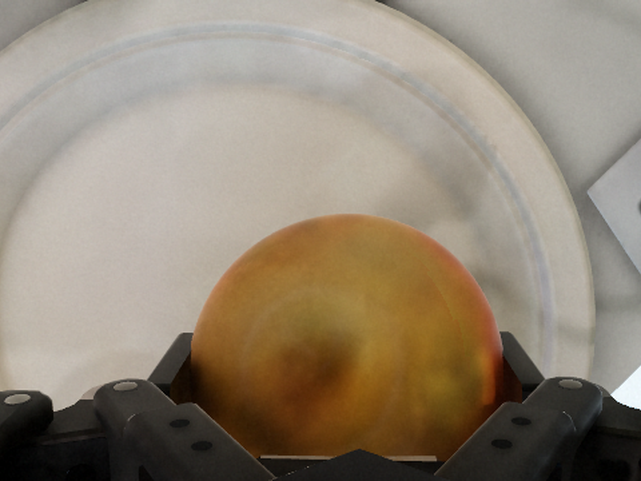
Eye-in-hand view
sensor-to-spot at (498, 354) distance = 163 mm.
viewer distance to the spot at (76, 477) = 137 mm.
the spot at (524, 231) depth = 224 mm.
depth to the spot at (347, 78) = 220 mm.
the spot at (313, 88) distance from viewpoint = 228 mm.
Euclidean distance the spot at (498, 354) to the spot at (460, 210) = 81 mm.
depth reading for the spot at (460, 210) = 236 mm.
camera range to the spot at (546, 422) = 115 mm.
